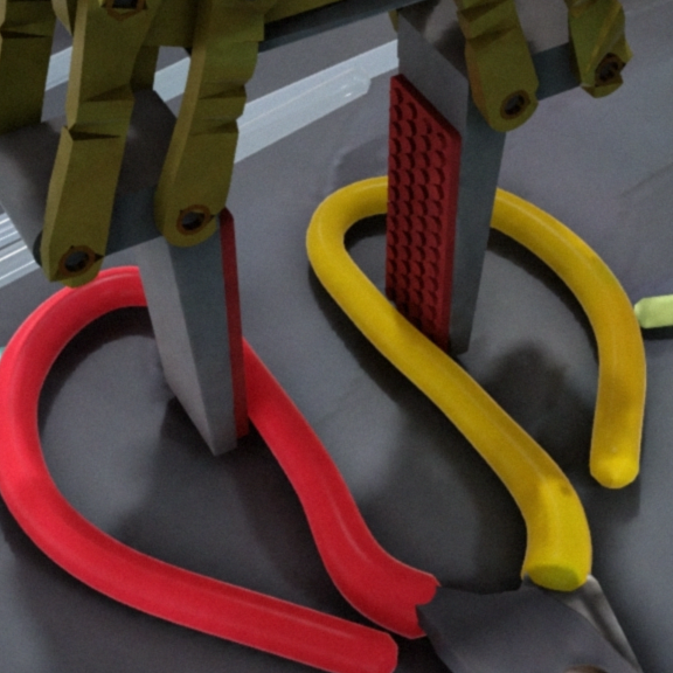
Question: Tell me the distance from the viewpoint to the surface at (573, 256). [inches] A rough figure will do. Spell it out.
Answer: Thirteen inches

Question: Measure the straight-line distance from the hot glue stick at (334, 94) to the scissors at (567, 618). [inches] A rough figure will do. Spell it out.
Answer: Six inches

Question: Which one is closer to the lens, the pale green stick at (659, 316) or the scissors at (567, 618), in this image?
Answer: The scissors

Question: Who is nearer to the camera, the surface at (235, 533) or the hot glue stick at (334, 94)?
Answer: The surface at (235, 533)

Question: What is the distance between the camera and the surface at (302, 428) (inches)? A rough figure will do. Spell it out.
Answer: Eleven inches

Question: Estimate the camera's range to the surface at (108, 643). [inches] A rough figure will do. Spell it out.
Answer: Eleven inches

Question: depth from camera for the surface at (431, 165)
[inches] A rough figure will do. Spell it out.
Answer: Eleven inches

